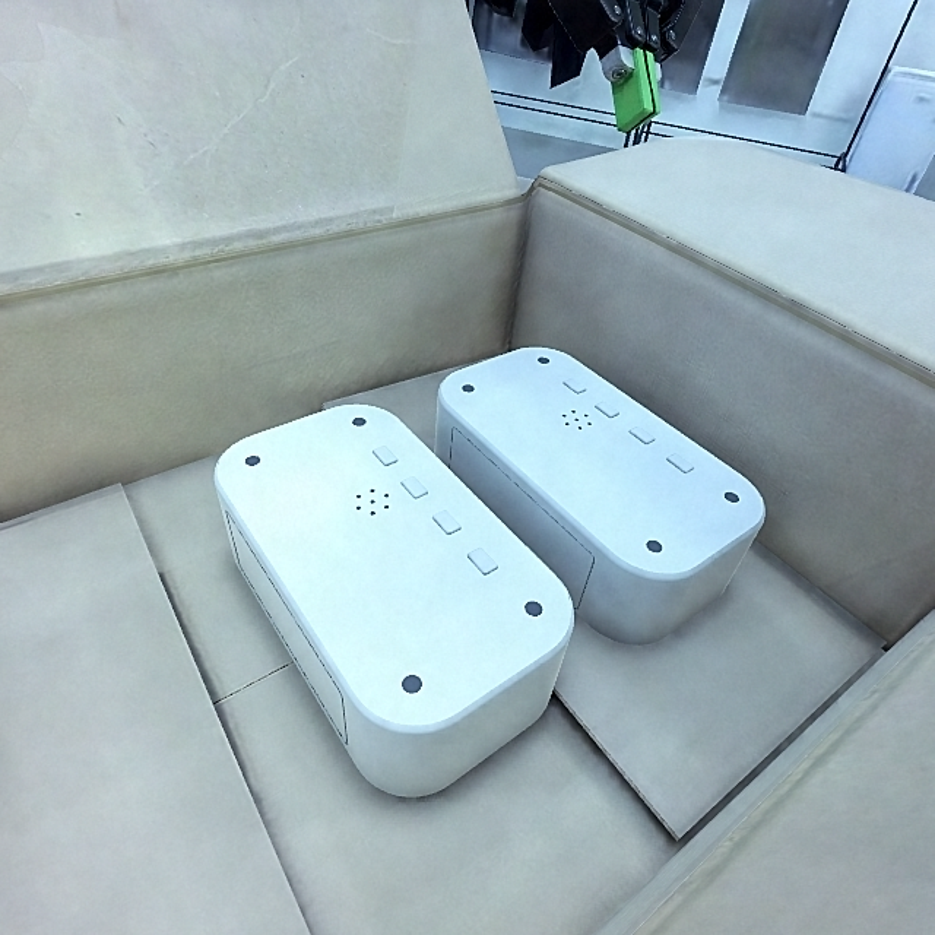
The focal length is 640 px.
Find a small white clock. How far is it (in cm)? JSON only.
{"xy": [363, 621], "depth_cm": 18.6}
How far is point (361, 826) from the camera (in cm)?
19.0
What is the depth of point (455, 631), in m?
0.185
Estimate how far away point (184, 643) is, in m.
0.225
